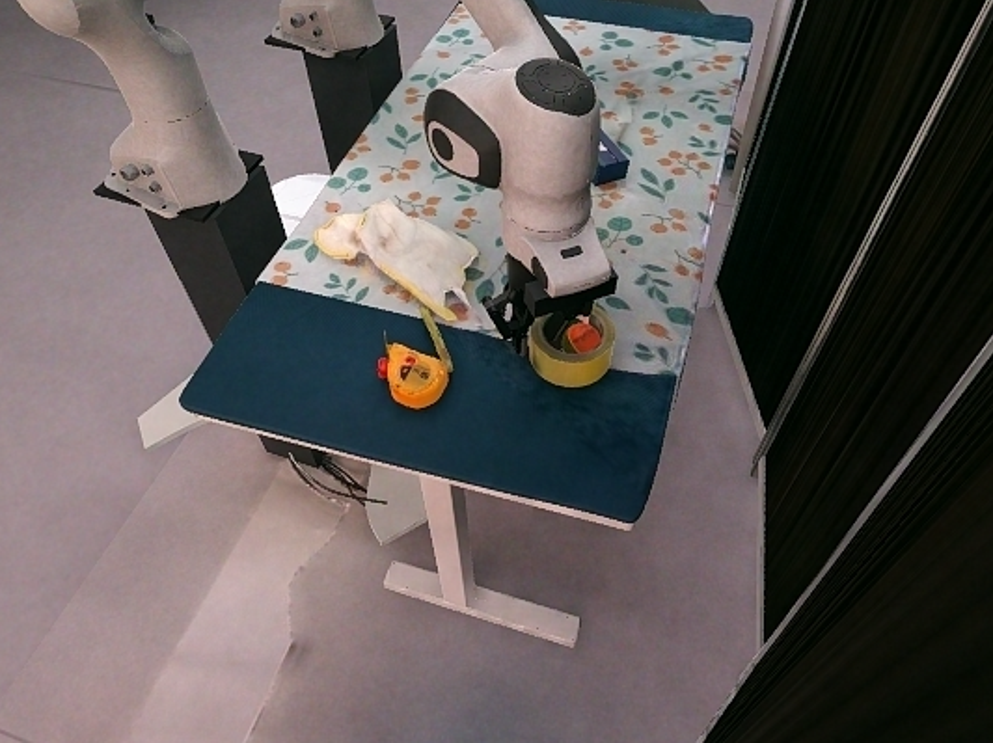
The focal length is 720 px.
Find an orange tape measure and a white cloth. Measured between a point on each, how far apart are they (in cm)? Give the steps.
Orange tape measure: at (423, 378), depth ~ 85.6 cm
White cloth: at (431, 254), depth ~ 101.3 cm
Gap across the image ~ 17.4 cm
Depth gap = 101.3 - 85.6 = 15.7 cm
Straight-line distance = sqrt(gap across the image**2 + depth gap**2) = sqrt(17.4**2 + 15.7**2) = 23.4 cm
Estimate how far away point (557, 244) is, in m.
0.69
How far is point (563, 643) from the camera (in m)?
1.42
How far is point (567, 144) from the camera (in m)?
0.61
